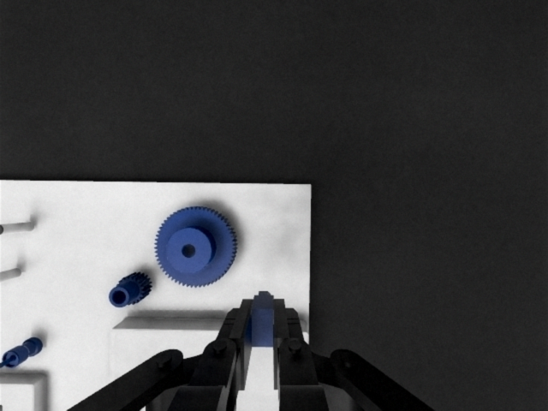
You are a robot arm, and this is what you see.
The gripper must shift which way to line up with the small blue cylindrical connector, left or right? Left.
which direction should the robot hand go, and how much, to face the small blue gear @ (134,293) straight on
I need it in meters. Left: 0.097 m, up: 0.001 m.
Measured only along the gripper's pointing direction, how far away from the fingertips is the small blue gear @ (134,293) in meters? 0.033 m.
Looking at the image, is the large blue gear @ (188,231) situated on the gripper's left or right? Left.
Teleop question: on the wrist feed, do I drive up or down to aim at the large blue gear @ (188,231)? Up.
Say whether I should move up or down, in my camera's view, to point at the small blue cylindrical connector. Down.
